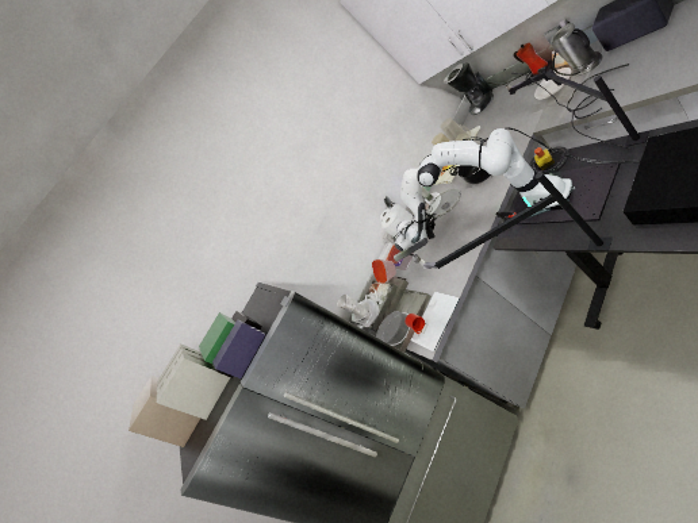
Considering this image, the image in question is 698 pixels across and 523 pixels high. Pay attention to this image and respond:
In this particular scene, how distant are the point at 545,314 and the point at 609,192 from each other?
39.30 inches

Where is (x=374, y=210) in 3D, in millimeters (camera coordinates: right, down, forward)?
(179, -361, 2527)

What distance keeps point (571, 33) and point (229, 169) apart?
202.6 centimetres

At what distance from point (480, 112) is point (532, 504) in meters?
2.55

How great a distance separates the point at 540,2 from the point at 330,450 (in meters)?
2.35

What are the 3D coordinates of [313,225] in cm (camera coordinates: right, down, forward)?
(-22.2, -23.6, 233.1)

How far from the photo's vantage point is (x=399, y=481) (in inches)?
70.93

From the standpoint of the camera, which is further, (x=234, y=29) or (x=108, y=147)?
(x=234, y=29)

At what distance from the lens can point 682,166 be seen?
1.20 m

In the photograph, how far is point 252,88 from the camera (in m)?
2.12

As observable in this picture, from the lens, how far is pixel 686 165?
47.05 inches

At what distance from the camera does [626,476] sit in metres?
1.71

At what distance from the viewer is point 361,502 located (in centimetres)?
171.2

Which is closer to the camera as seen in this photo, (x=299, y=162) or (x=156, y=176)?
(x=156, y=176)

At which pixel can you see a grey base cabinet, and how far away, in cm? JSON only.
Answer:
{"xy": [491, 342], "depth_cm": 204.0}

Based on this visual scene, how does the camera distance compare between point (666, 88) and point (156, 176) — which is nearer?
point (666, 88)

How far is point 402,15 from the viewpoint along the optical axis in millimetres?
2190

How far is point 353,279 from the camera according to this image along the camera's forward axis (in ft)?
8.13
